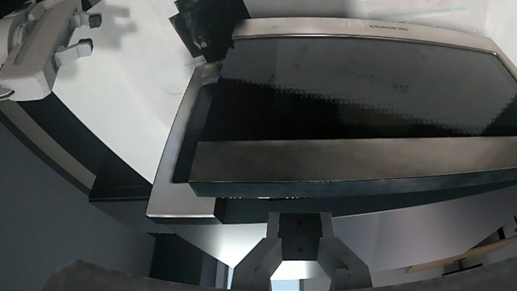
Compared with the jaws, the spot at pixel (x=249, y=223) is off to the left.
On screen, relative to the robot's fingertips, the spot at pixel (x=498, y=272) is lower.
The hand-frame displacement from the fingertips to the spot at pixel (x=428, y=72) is 181 mm to the right, 19 mm up and 231 mm forward.
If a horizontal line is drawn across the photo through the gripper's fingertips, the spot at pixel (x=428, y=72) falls above it.
